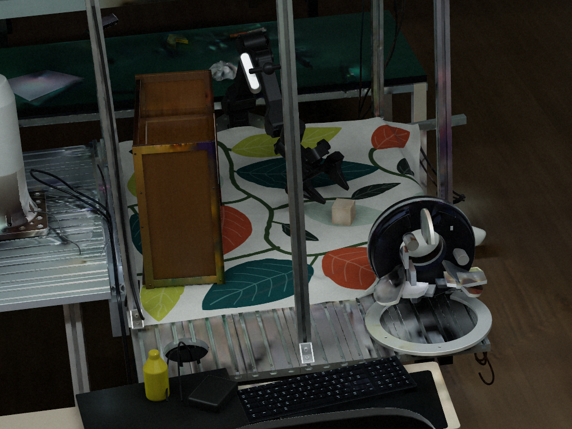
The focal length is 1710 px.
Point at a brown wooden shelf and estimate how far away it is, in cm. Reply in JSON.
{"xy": [168, 123], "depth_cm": 432.0}
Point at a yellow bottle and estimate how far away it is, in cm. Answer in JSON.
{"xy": [158, 367], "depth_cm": 365.8}
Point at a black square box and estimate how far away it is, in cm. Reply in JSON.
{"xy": [213, 392], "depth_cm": 367.1}
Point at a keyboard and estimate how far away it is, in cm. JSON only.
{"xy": [390, 372], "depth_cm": 374.8}
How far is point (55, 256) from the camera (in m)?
4.18
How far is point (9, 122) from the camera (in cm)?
417.9
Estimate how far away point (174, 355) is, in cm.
391.7
